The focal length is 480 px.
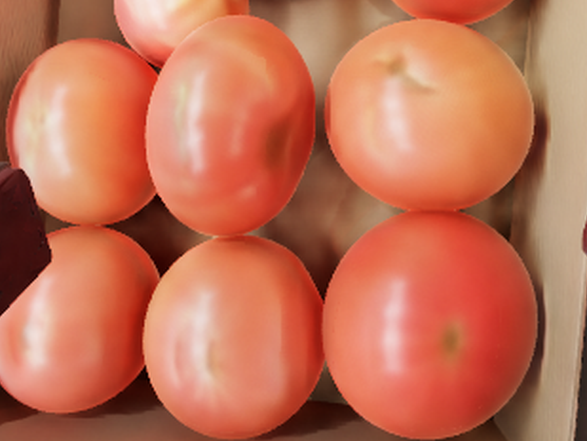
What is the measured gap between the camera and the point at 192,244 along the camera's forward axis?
11.87 inches

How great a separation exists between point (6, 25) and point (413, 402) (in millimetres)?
283

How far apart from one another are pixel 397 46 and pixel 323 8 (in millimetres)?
90

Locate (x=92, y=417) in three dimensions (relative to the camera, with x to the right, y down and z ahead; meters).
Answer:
(-0.104, 0.103, 0.264)

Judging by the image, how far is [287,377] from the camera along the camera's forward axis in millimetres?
226

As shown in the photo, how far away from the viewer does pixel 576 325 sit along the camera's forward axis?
0.638 ft

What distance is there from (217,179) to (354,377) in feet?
0.352

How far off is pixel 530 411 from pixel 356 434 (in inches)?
3.54

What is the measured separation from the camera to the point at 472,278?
0.649ft

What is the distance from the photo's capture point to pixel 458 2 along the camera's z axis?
22.6 centimetres

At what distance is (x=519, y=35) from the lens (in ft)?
0.865

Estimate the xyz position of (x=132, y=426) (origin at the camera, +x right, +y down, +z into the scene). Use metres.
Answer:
(-0.081, 0.106, 0.256)

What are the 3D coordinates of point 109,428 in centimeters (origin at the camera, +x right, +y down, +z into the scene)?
(-9.1, 10.5, 25.3)

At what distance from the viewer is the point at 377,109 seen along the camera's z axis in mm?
208

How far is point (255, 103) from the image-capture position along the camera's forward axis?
20.3 centimetres

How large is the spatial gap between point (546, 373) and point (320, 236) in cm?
13.9

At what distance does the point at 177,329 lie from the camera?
225 mm
